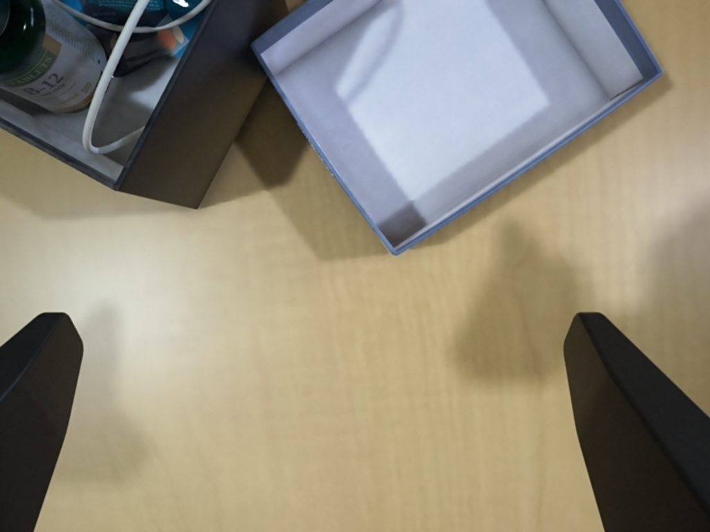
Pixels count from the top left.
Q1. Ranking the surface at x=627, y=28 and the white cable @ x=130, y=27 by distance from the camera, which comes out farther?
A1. The surface at x=627, y=28

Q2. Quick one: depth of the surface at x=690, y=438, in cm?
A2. 7.6 cm

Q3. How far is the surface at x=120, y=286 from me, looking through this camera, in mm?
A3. 343 mm

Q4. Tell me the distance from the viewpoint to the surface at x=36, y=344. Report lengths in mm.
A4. 91 mm

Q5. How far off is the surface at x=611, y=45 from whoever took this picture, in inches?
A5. 11.8 in

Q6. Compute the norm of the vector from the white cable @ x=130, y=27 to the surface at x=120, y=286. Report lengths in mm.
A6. 191 mm

